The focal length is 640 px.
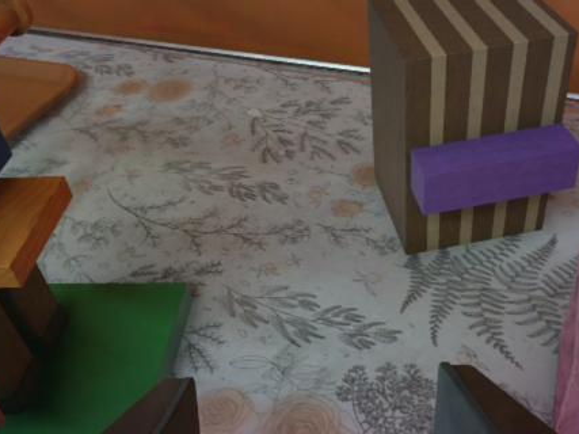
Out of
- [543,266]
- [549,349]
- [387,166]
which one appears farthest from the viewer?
[387,166]

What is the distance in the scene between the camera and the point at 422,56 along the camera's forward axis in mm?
300

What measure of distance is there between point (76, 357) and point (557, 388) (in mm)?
239

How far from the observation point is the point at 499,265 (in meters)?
0.37

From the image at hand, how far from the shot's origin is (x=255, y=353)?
0.34 metres

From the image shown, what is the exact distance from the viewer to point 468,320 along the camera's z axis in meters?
0.34

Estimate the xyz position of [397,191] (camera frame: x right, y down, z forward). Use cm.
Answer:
(6.3, -1.5, 37.0)

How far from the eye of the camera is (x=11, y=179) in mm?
288

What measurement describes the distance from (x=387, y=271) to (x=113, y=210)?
19.9 cm

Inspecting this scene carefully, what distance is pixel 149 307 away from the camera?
35.4cm

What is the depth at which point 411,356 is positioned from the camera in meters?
0.33

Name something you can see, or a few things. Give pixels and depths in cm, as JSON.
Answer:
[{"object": "brown striped block", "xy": [482, 147], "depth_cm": 32.6}]

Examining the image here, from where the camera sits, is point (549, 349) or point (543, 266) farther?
point (543, 266)

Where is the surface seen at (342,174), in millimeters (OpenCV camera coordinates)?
(37, -30, 450)

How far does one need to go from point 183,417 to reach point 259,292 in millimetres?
288

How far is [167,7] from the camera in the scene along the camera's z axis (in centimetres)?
66.4

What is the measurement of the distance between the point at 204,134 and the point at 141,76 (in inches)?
5.13

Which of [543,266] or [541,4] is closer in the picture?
[541,4]
